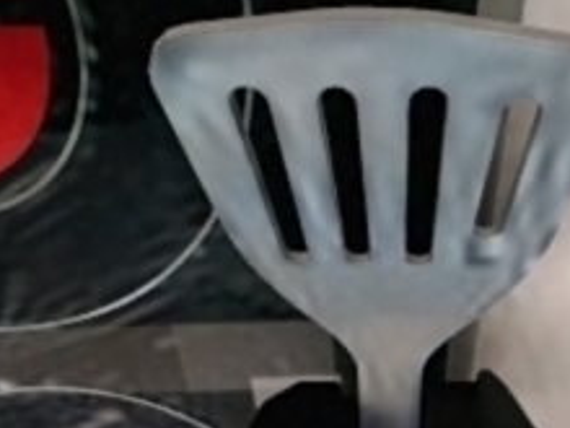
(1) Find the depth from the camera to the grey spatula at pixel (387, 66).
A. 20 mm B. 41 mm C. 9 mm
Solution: B.
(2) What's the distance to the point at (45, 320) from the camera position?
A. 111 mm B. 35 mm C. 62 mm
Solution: A.
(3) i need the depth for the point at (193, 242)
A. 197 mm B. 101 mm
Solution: B.
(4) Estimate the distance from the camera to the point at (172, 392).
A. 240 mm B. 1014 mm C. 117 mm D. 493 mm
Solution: C.
